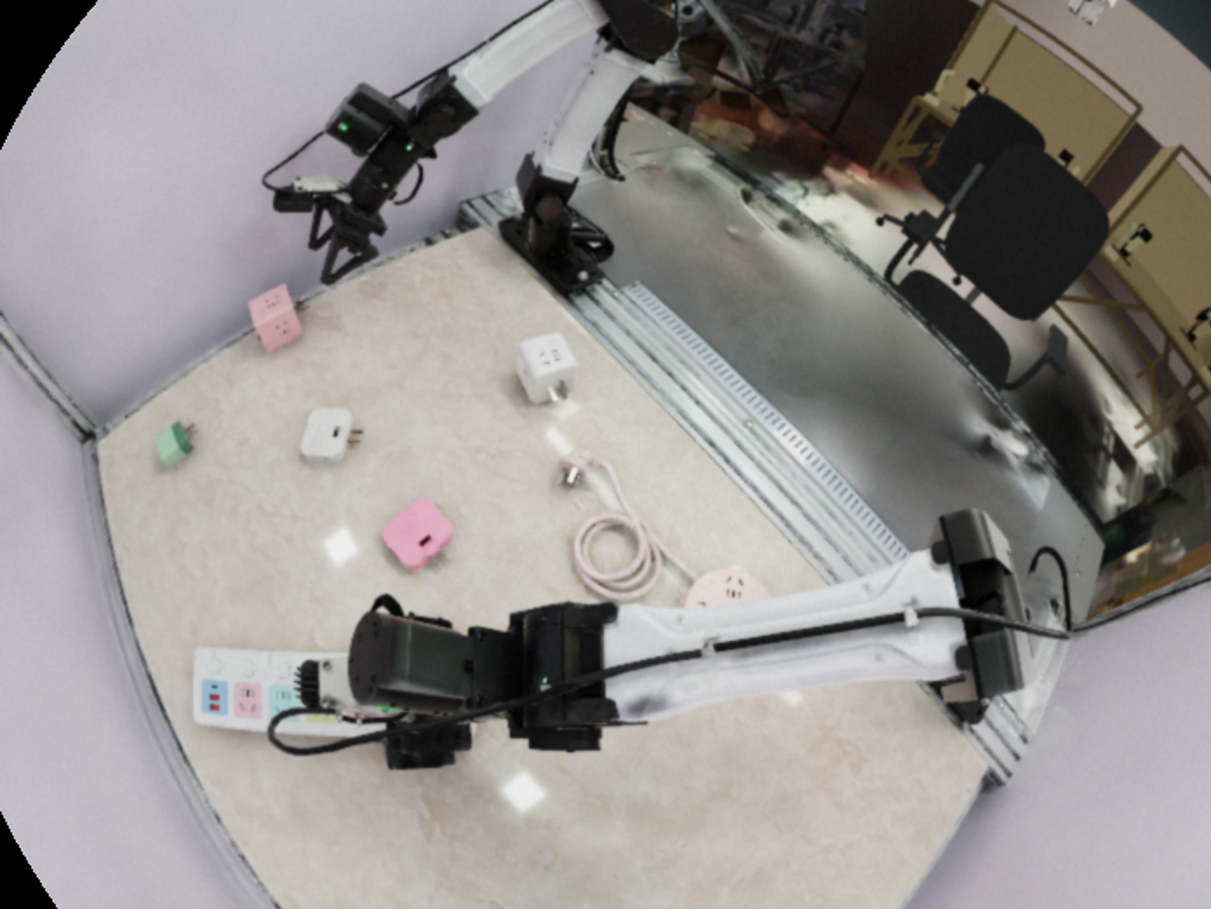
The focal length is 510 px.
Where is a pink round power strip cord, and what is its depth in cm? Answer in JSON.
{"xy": [576, 460], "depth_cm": 53.7}
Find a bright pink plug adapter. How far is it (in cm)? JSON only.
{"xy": [420, 542], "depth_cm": 47.4}
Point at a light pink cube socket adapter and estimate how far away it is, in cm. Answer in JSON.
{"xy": [272, 307], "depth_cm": 49.8}
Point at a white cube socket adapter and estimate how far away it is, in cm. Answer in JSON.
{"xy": [552, 375], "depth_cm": 56.4}
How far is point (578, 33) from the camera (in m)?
0.407
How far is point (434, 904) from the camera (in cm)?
32.4
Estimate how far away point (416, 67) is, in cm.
48.2
